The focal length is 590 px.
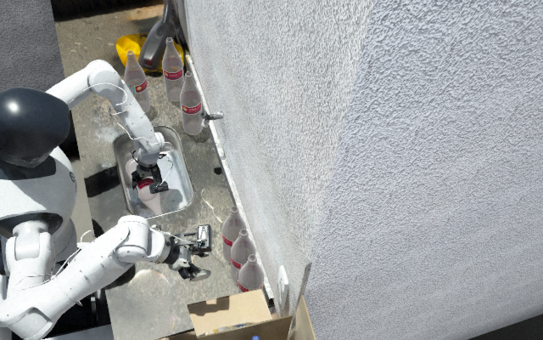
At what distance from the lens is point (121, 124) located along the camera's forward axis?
2.443 m

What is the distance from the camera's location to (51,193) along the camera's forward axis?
1743 millimetres

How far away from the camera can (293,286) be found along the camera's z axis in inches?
65.40

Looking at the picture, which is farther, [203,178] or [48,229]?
[203,178]

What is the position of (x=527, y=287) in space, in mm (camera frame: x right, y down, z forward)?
(1055, 485, 2429)

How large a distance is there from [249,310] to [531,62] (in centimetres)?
102.5

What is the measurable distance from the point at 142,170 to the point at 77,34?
0.865m

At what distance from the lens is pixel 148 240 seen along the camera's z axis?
152.3cm

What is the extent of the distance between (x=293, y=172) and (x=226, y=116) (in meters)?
0.739

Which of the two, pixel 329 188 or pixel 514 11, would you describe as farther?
pixel 329 188

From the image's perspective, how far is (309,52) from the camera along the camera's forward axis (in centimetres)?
109.1

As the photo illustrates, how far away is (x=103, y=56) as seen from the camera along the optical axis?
104.50 inches

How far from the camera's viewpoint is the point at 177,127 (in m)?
2.448

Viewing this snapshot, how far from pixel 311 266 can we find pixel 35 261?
29.82 inches

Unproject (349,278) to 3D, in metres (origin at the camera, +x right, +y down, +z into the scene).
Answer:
(0.219, 0.302, 1.642)

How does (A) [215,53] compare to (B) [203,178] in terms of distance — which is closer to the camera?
(A) [215,53]

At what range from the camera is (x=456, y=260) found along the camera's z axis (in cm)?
182.6
